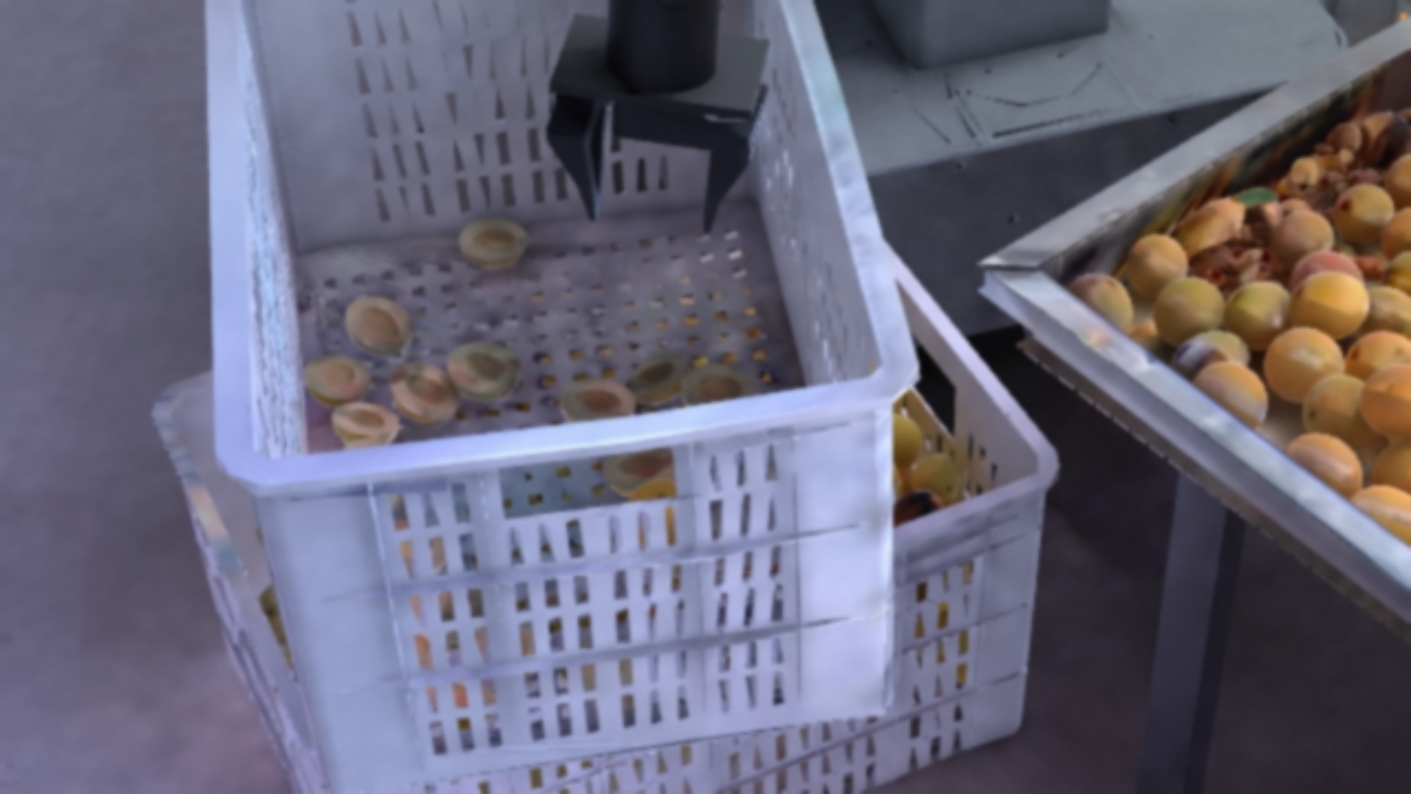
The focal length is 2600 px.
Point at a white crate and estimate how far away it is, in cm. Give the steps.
Position in the image: (386, 664)
Opposite edges: (214, 398), (914, 383)
Span in the image = sqrt((914 - 214)^2 + (398 - 383)^2) = 700 px
True span: about 35.7 cm
Depth = focal length * true span / span in the image = 2600 * 35.7 / 700 = 132.6 cm
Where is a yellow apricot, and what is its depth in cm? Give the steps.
Position in the image: (1323, 309)
Opposite edges: (1292, 292), (1366, 314)
Span in the image = sqrt((1366 - 1292)^2 + (314 - 292)^2) = 77 px
True span: about 4.4 cm
Depth = focal length * true span / span in the image = 2600 * 4.4 / 77 = 148.6 cm
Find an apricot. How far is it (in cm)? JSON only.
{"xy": [1209, 223], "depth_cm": 158.3}
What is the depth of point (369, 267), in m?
1.810
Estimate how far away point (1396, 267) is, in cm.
154.8
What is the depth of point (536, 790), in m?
1.650
